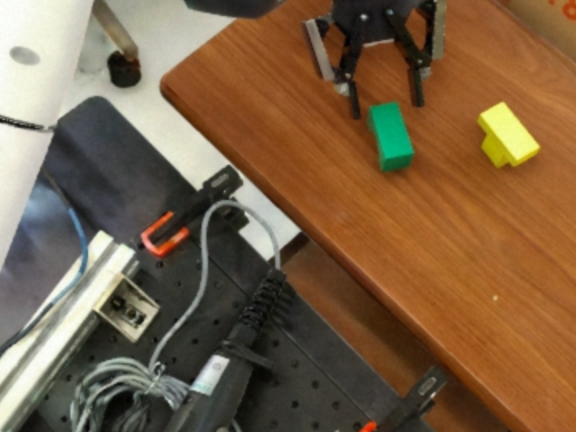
Estimate the distance between the camera and the green arch block at pixel x=391, y=120. Use inches.

34.8 inches

How far does the yellow block at pixel x=500, y=128 lie from the point of view of this shot? Use inches.

34.1 inches

What's the length of the vector from the black handheld controller at pixel x=204, y=408 to the yellow block at pixel x=500, y=128? Use inches.

15.6 inches

What is the depth value of the black handheld controller at pixel x=204, y=408? Use inches.

27.9 inches

